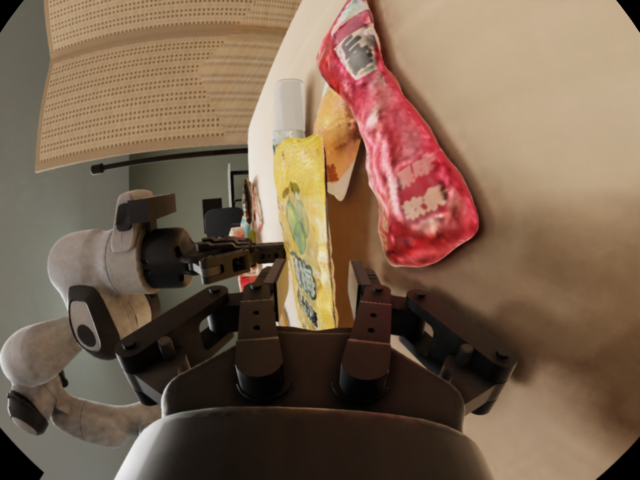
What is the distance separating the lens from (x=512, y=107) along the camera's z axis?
0.067 meters

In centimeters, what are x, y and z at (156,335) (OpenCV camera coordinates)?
(-5.6, 3.3, 7.4)

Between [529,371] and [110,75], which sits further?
[110,75]

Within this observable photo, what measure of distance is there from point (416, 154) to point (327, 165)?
0.296ft

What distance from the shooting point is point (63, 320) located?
0.970ft

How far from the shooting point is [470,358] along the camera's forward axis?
72 mm

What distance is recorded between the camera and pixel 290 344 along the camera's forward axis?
0.079 metres

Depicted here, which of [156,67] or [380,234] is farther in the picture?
[156,67]

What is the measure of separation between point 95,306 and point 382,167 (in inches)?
13.32

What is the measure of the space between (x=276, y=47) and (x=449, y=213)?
1183mm

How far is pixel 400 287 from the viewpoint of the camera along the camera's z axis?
146 millimetres

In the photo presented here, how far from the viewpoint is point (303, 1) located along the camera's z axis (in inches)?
9.44

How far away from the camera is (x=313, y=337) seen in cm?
8.2

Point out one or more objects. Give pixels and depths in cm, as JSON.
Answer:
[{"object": "black rod", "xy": [96, 170], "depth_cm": 68.3}, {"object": "yellow green plum snack bag", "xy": [312, 242], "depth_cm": 18.1}, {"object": "red snack packet", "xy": [431, 203], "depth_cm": 9.9}]

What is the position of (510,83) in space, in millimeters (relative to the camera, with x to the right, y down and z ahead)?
(68, -56, 65)

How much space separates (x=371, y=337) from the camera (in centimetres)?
7.3

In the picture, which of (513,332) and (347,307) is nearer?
(513,332)

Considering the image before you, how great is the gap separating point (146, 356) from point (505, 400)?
0.447ft
